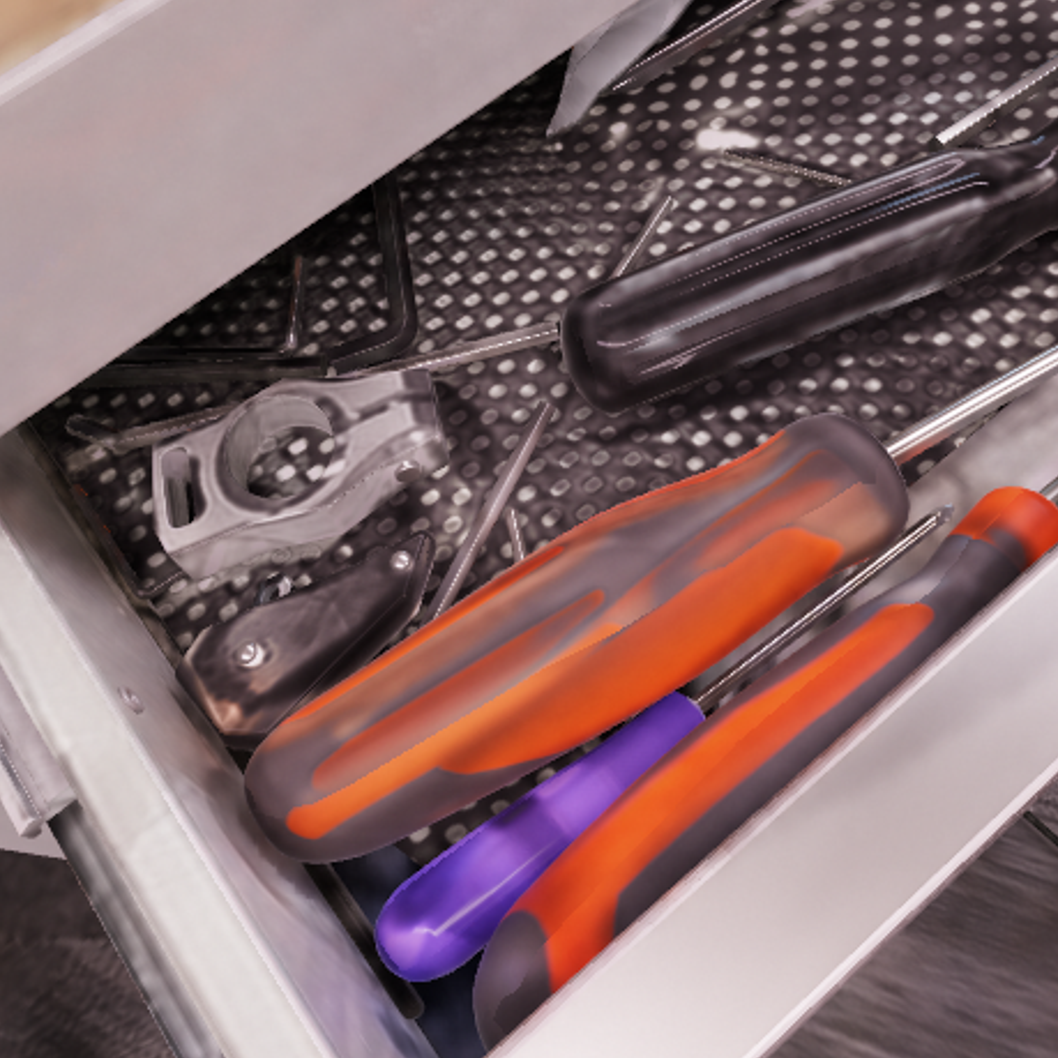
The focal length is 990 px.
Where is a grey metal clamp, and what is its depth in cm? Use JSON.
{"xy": [231, 519], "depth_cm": 17.4}
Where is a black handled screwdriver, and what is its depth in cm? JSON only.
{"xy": [837, 254], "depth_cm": 17.1}
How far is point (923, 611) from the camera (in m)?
0.149
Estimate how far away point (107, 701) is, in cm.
13.3
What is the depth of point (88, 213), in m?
0.114
